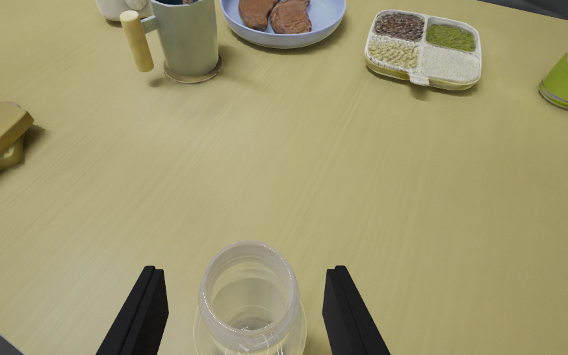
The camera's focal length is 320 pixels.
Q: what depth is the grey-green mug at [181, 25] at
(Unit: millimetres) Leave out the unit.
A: 386
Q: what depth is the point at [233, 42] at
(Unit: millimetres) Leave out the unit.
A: 515
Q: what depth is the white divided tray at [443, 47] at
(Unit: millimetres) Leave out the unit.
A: 504
